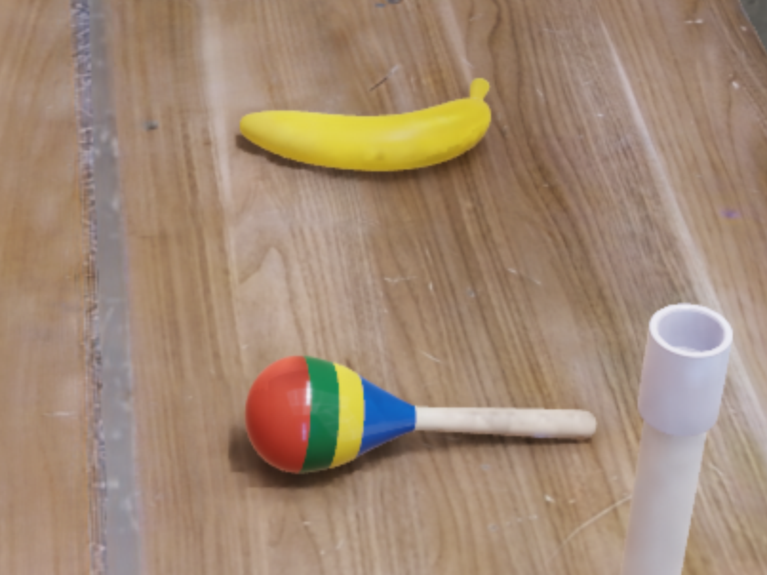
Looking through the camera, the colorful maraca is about 1035 millimeters away.
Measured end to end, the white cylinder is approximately 55 millimeters.
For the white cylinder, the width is 33 millimeters.
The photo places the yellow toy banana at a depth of 1280 millimeters.
